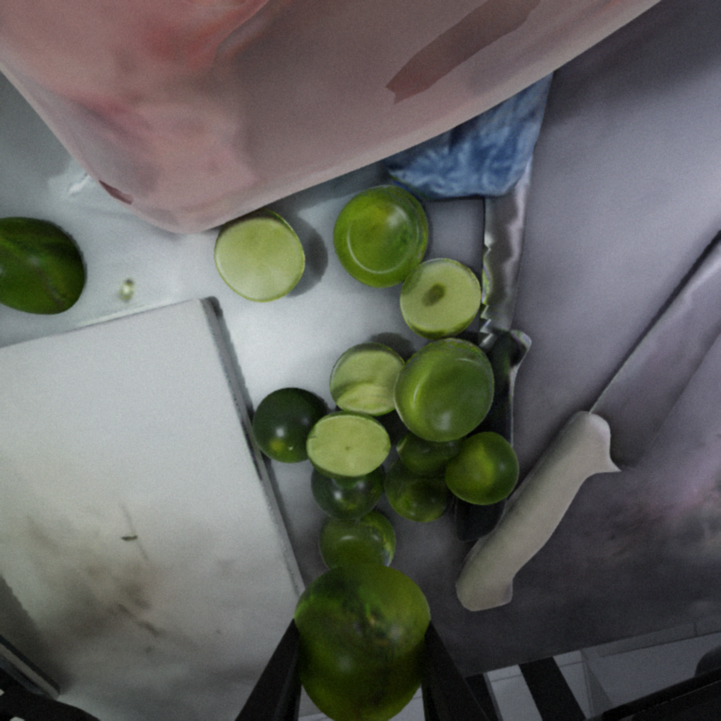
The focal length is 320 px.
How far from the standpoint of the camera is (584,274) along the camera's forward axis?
0.586 feet

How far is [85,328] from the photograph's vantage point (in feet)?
0.565

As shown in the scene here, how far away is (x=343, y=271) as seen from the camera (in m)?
0.178

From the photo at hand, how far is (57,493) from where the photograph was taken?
191 millimetres

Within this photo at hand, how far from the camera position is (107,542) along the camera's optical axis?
0.647ft

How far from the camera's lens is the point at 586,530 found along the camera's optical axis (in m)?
0.210

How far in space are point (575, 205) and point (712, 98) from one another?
81 mm

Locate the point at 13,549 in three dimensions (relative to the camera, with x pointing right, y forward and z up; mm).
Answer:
(-214, 198, -117)

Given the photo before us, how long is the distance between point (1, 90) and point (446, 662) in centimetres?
30.4

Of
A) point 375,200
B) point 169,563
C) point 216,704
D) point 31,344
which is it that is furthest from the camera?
point 216,704

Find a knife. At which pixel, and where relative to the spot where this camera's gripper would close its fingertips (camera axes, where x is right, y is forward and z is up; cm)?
(535, 501), offset (10.1, 8.3, 0.5)

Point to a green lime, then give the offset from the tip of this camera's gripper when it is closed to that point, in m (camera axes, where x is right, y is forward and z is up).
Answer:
(370,643), offset (0.002, -0.018, 0.012)

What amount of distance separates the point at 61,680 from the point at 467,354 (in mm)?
342

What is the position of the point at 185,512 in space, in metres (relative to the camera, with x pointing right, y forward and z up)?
(-0.106, 0.194, -0.091)

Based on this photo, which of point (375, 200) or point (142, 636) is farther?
point (142, 636)

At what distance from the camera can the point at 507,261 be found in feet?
0.564

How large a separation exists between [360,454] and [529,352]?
11.3 cm

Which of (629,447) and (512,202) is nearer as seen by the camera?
(512,202)

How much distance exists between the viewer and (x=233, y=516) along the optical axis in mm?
194
